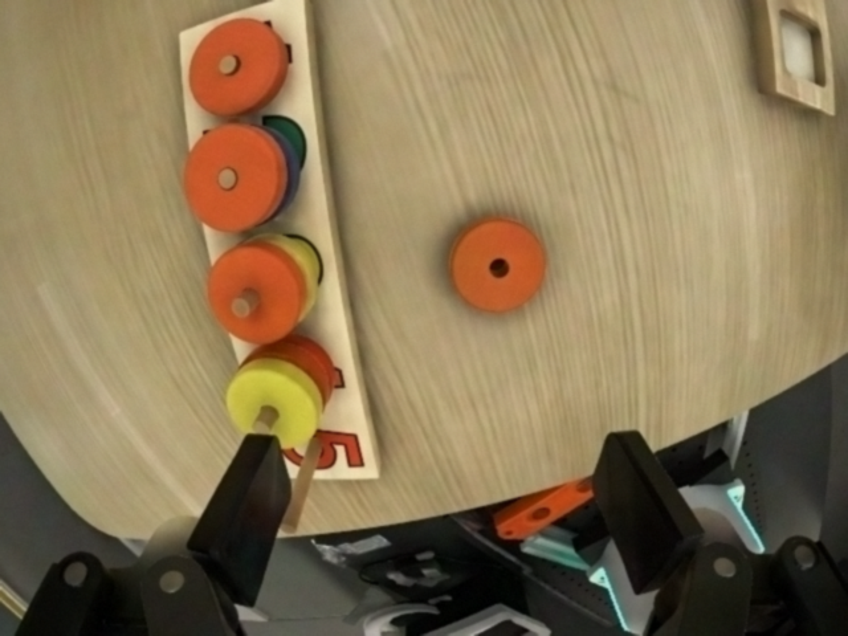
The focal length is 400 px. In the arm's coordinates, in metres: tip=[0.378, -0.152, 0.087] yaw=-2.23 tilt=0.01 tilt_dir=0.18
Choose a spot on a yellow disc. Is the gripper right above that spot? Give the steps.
Yellow disc: at (272, 374)
Where the gripper would land: (438, 321)
Offset right in the image ≈ -0.057 m
Offset up in the image ≈ -0.001 m
Image right, in the arm's axes = (cos(yaw), sin(yaw)) = (cos(-2.23), sin(-2.23)) = (-0.612, -0.790)
Image up, in the arm's axes = (-sin(yaw), cos(yaw)) = (0.790, -0.612)
Move = offset right × image right + offset up × image up = -0.057 × (-0.612, -0.790) + (-0.001) × (0.790, -0.612) = (0.034, 0.046) m
Target = tip + move = (0.378, -0.152) + (0.034, 0.046) = (0.412, -0.106) m
Length of the move = √(0.034² + 0.046²) = 0.057 m
Lined up (within 0.02 m)? 0.057 ≥ 0.02, so no
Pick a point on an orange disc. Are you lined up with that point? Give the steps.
Orange disc: at (263, 351)
Where the gripper would land: (438, 321)
Offset right in the image ≈ -0.065 m
Offset up in the image ≈ 0.001 m
Image right, in the arm's axes = (cos(yaw), sin(yaw)) = (cos(-2.23), sin(-2.23)) = (-0.612, -0.790)
Image up, in the arm's axes = (-sin(yaw), cos(yaw)) = (0.790, -0.612)
Move = offset right × image right + offset up × image up = -0.065 × (-0.612, -0.790) + 0.001 × (0.790, -0.612) = (0.041, 0.051) m
Target = tip + move = (0.378, -0.152) + (0.041, 0.051) = (0.419, -0.101) m
Length of the move = √(0.041² + 0.051²) = 0.065 m
Lined up (within 0.02 m)? 0.065 ≥ 0.02, so no
